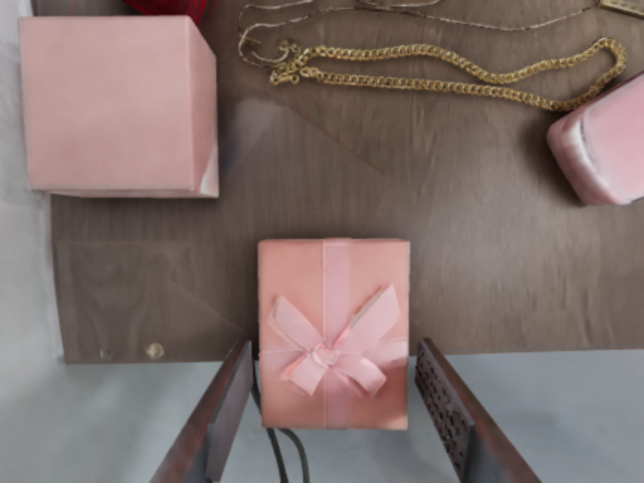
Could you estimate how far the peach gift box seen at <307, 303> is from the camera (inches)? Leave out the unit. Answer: 5.2
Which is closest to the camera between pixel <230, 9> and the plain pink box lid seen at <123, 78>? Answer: plain pink box lid seen at <123, 78>
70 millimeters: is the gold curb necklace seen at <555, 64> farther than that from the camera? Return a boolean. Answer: True
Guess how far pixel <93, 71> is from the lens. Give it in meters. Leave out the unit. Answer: 0.120
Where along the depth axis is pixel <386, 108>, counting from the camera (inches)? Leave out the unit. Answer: 6.0
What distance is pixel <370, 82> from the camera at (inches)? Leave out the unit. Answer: 5.8
